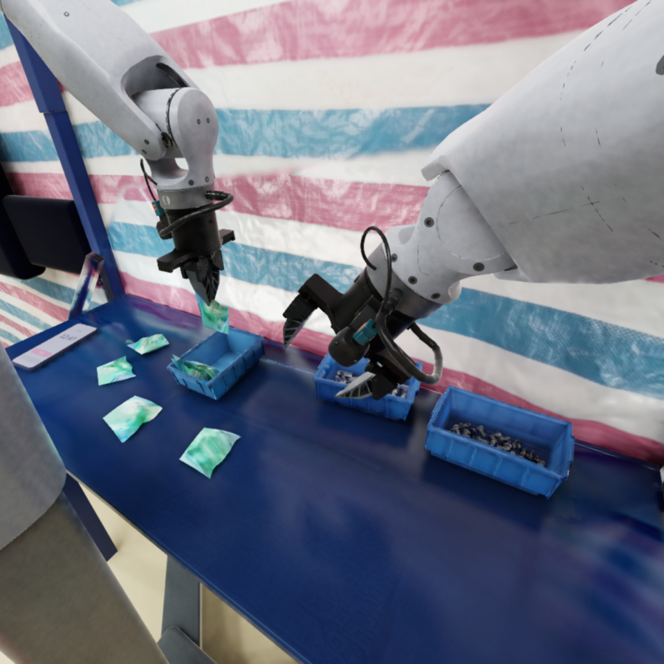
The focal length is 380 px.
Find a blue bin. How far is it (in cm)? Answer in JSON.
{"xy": [549, 429], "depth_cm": 47.3}
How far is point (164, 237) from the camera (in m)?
0.57
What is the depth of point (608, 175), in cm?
12.7
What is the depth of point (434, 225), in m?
0.26
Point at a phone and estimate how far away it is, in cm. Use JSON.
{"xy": [36, 358], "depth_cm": 74.4}
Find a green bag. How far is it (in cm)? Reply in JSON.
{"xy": [214, 446], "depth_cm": 51.6}
